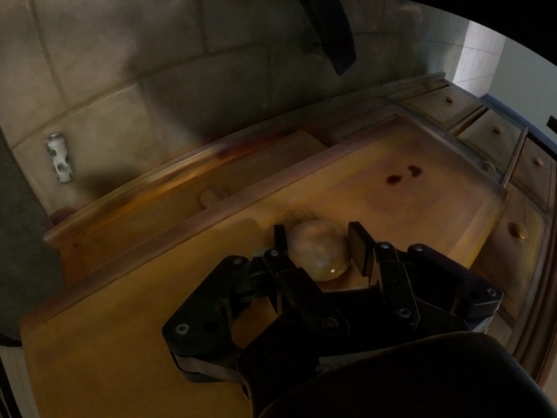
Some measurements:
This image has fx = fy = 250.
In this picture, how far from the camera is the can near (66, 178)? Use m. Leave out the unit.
0.388
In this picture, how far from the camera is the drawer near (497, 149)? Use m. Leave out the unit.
0.599
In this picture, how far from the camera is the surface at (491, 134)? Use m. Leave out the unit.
0.661
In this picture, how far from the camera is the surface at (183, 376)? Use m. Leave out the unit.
0.078
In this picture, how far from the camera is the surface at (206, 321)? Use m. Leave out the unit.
0.078
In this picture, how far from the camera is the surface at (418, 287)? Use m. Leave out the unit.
0.121
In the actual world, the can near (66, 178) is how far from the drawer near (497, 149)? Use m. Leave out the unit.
1.175
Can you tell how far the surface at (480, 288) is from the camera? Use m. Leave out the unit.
0.081
